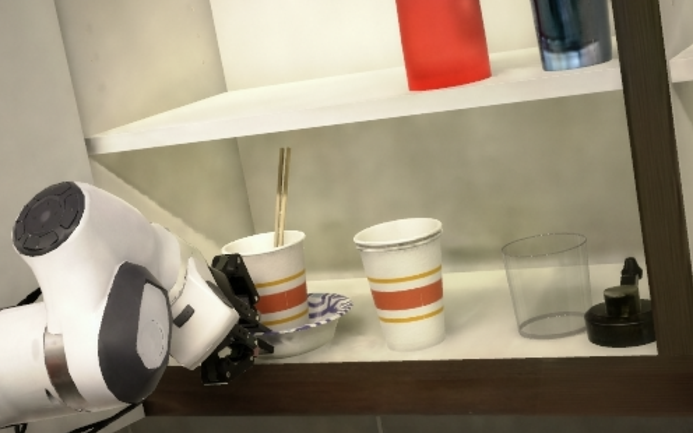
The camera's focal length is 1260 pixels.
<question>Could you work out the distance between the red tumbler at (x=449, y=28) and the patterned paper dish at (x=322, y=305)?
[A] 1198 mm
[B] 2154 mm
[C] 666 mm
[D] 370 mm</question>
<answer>D</answer>
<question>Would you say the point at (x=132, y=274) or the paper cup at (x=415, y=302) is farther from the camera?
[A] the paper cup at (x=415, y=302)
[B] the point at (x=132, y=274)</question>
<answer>A</answer>
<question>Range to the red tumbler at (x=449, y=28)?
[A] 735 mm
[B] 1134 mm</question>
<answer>B</answer>
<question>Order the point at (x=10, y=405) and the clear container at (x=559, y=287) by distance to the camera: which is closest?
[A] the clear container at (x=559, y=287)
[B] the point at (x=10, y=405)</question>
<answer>B</answer>
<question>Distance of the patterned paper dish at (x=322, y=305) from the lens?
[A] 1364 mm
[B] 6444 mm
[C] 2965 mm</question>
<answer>A</answer>
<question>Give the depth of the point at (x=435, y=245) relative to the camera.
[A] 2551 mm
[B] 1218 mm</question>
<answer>B</answer>
